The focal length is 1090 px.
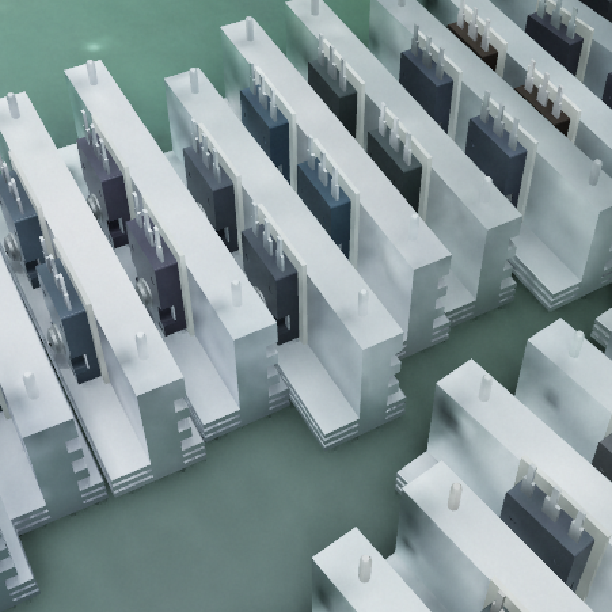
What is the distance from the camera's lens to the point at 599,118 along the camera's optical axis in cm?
24.7

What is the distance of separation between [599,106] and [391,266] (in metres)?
0.07

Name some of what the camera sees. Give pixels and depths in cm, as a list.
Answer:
- heat sink bar (52,475): 20.2 cm

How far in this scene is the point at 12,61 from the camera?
1.011ft

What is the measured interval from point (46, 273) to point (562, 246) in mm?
113

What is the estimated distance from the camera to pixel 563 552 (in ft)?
0.58

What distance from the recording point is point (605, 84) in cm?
26.2

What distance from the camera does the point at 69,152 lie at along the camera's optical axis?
273mm

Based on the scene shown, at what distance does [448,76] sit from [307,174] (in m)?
0.05

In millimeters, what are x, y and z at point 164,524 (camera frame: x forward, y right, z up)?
(211, -27, -42)

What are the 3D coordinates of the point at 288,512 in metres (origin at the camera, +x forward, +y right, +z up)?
(0.213, -0.003, -0.040)

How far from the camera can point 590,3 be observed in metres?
0.28

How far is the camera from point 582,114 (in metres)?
0.25

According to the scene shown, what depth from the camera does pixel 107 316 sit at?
0.21 meters
